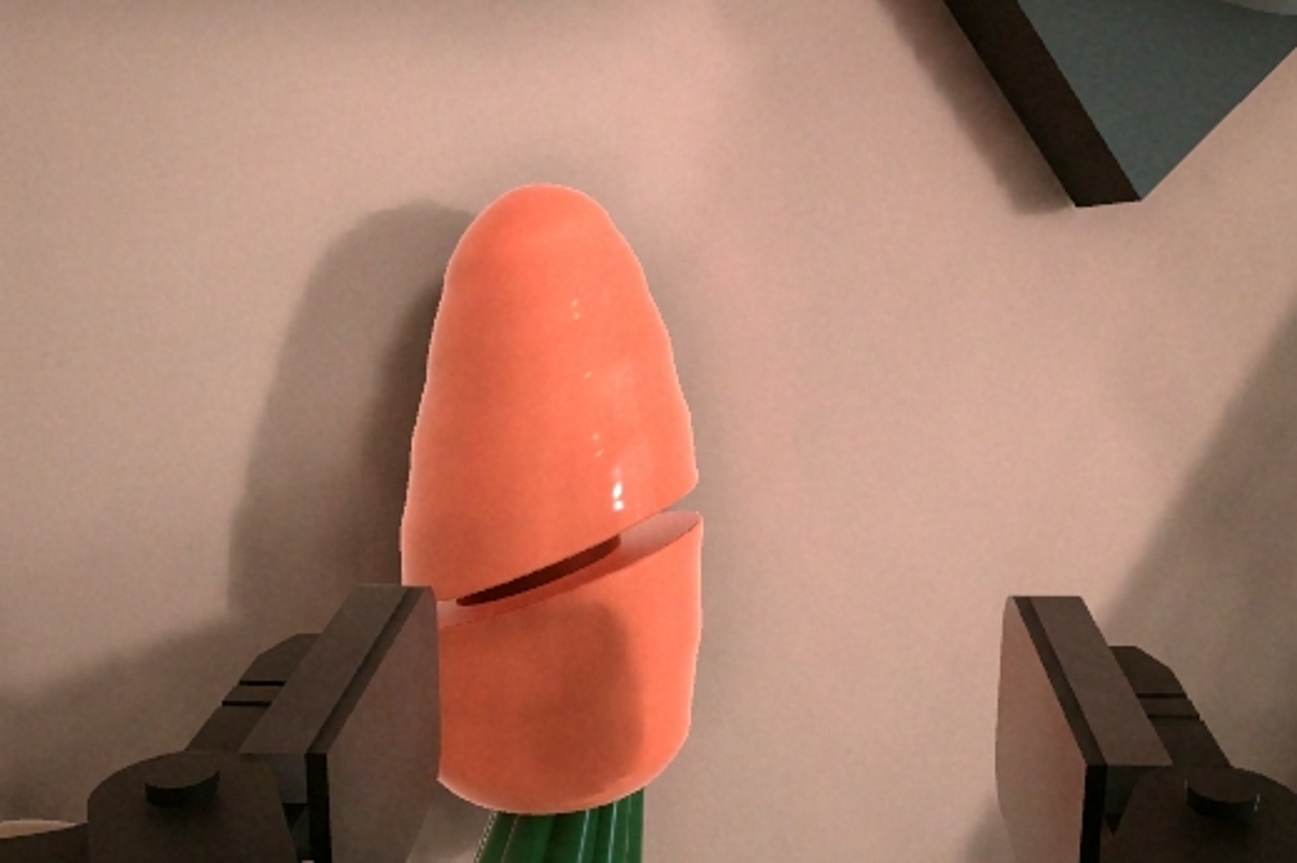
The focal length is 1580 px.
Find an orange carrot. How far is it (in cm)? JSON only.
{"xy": [554, 422], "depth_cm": 18.1}
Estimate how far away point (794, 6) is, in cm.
23.4
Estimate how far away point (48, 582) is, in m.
0.189
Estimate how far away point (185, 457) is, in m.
0.196
